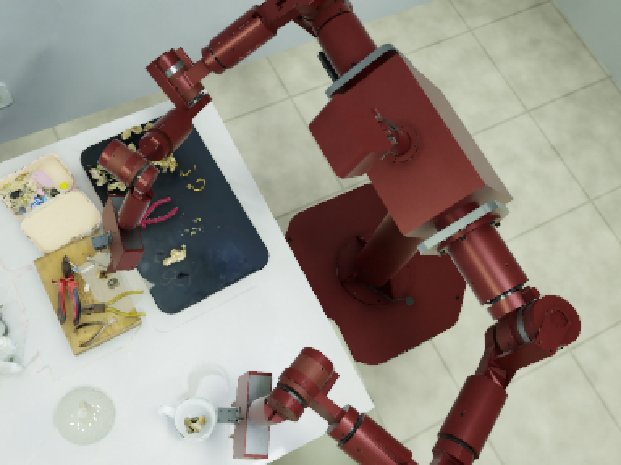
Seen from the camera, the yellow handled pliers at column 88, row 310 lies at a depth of 1.39 m.
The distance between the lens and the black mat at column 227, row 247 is 1.51 m.
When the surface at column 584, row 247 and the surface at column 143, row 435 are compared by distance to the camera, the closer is the surface at column 143, row 435.
